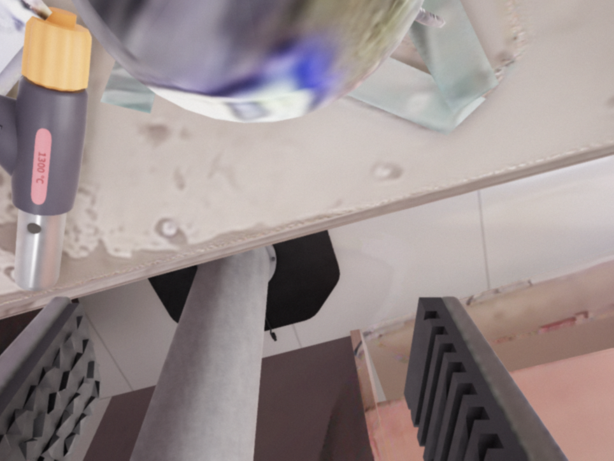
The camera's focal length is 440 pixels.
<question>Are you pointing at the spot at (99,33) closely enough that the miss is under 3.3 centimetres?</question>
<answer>no</answer>
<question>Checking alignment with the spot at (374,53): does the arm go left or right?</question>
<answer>right</answer>
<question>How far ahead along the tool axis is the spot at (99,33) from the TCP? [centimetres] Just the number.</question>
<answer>1.7</answer>
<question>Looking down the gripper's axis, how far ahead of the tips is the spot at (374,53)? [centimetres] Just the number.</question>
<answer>1.5</answer>
